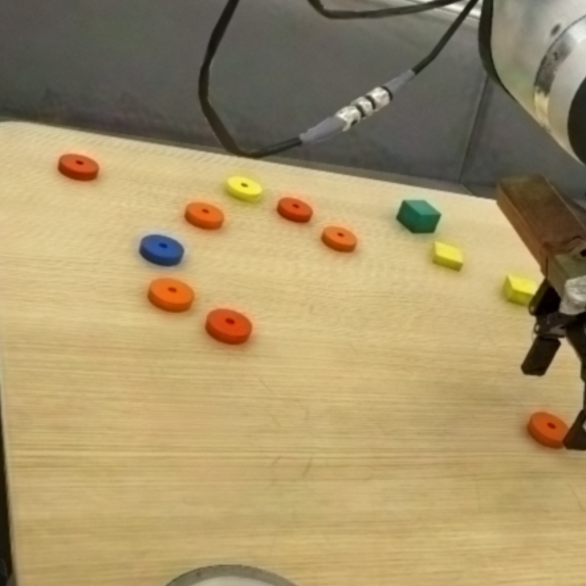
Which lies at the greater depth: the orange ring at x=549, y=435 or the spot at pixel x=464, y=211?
spot at pixel x=464, y=211

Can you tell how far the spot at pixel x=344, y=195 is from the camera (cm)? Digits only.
108

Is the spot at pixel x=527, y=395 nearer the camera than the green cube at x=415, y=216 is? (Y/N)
Y.

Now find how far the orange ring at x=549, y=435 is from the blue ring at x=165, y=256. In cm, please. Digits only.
35

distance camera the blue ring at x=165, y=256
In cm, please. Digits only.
83

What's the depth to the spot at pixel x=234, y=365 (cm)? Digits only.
74

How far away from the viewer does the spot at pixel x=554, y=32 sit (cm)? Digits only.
59

